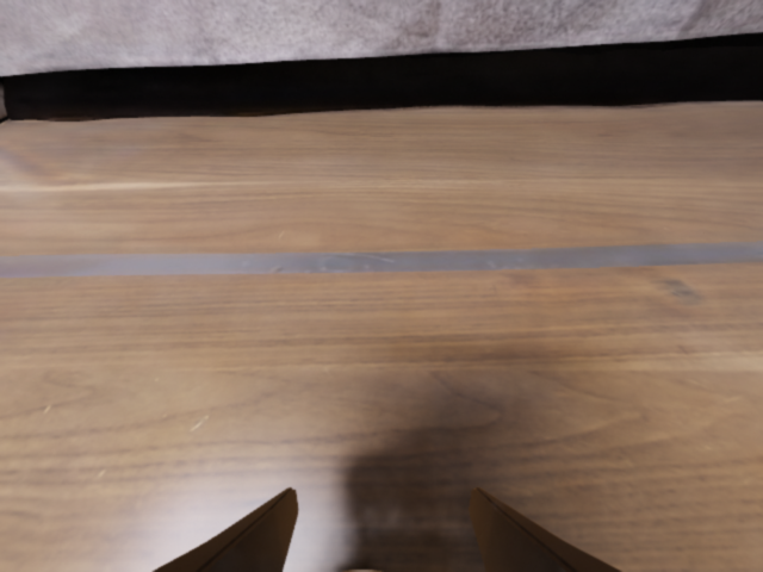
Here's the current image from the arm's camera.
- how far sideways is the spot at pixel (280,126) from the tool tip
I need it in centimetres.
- 12.1 cm to the left.
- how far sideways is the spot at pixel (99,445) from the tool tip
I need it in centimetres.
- 13.9 cm to the left.
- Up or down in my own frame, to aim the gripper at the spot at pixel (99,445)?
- Down.
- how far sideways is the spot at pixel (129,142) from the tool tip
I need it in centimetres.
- 28.6 cm to the left.
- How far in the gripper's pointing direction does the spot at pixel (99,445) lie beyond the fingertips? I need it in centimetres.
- Around 3.4 cm.
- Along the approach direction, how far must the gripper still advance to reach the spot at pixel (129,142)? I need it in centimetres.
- Around 26.1 cm.
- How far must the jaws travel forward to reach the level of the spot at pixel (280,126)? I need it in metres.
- Around 0.285 m.
